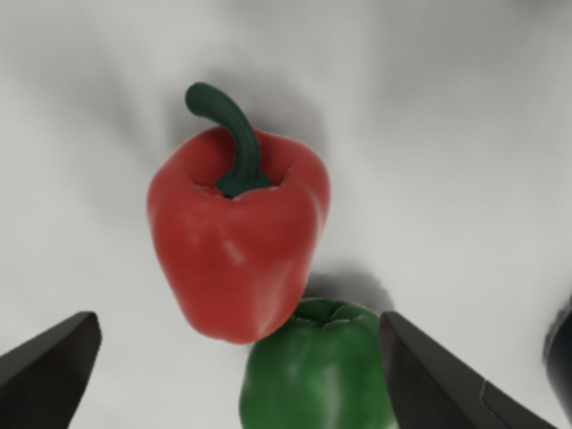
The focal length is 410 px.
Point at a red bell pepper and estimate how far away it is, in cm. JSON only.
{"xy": [248, 222], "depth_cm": 11.0}
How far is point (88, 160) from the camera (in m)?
0.163
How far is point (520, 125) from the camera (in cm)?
15.5
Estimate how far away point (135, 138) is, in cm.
15.7
